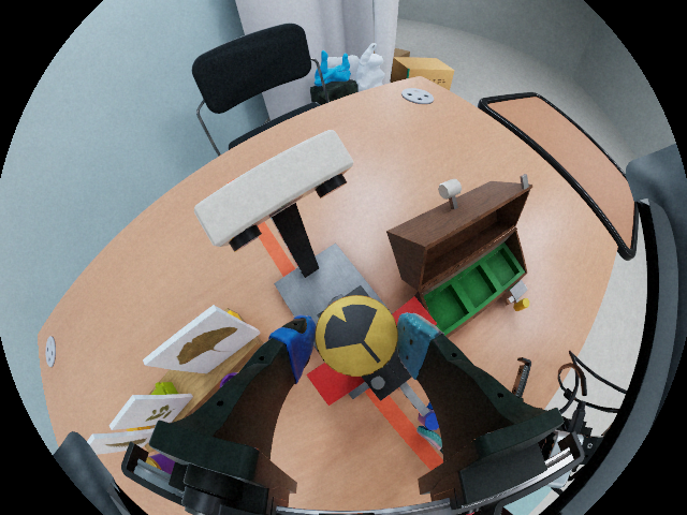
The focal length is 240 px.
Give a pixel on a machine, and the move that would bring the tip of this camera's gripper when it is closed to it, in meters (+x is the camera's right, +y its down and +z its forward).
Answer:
(311, 281), offset (-0.045, -0.002, 0.178)

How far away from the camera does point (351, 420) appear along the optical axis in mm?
237

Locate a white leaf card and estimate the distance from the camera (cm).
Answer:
(137, 416), 14.3 cm

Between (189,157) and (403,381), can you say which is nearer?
(403,381)

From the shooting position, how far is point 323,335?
0.366 ft

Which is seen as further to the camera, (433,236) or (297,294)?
(297,294)

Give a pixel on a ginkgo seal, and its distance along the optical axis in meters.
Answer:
(352, 322), 0.114 meters

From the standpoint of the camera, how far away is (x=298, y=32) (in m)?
0.62

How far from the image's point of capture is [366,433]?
0.23m

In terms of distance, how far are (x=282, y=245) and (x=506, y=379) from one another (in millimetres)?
360

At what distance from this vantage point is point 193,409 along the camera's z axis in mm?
217

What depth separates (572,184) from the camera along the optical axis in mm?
374

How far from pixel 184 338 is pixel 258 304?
0.470 ft

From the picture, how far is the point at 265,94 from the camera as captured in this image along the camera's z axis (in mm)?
1148

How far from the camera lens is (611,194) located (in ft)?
1.21

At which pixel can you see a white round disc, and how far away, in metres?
(409,96), 0.489 metres

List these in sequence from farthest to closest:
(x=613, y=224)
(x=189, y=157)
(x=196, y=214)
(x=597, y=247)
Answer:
(x=189, y=157)
(x=613, y=224)
(x=597, y=247)
(x=196, y=214)

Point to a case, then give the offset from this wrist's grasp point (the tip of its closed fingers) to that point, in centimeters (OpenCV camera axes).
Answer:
(476, 210), offset (12.3, -7.7, 9.2)

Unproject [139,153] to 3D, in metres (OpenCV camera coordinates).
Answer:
(-0.824, -0.417, 0.668)

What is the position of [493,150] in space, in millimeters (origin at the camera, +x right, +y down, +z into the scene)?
(315, -225, 409)

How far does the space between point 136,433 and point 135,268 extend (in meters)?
0.29

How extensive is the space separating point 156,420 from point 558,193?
770mm
